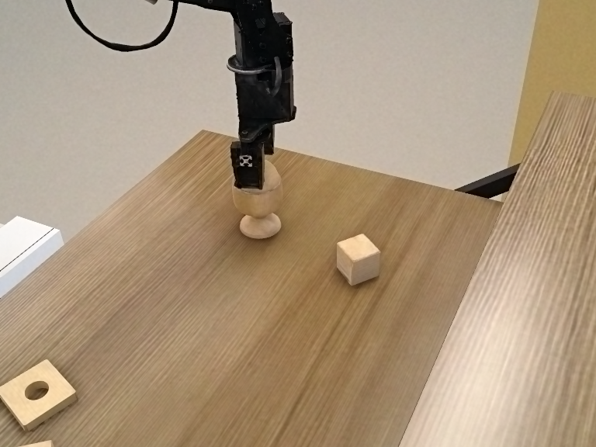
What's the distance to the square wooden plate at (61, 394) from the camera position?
52.0 cm

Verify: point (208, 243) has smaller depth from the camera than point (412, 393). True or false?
false

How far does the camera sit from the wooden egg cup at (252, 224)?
67.8 cm

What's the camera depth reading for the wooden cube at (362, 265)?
61.0 cm

